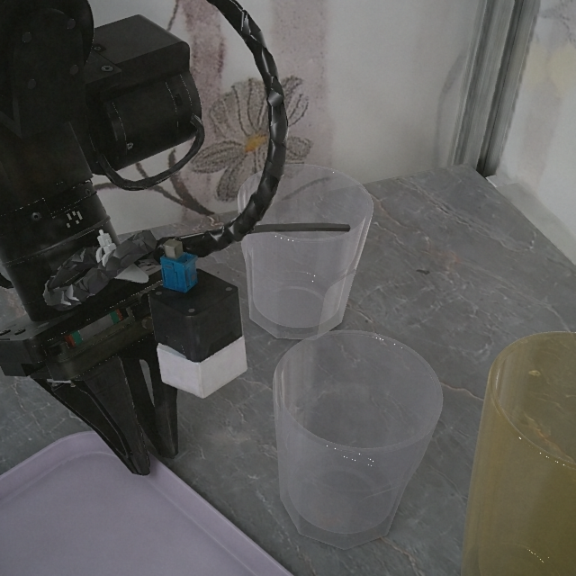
* **Euclidean pixel (502, 67)–the clear glass at (346, 450) (cm):** 45.0
* **farther from lens, pixel (511, 74) or the clear glass at (346, 450):** pixel (511, 74)
* **distance from pixel (511, 74) to pixel (58, 289) (cm):** 47.4
* **pixel (502, 67) depth value (cm):** 78.7
* **estimated depth of pixel (321, 126) (cm):** 78.4
* **pixel (176, 493) z distance from camera (cm):** 52.1
* **pixel (254, 472) depth (cm):** 54.8
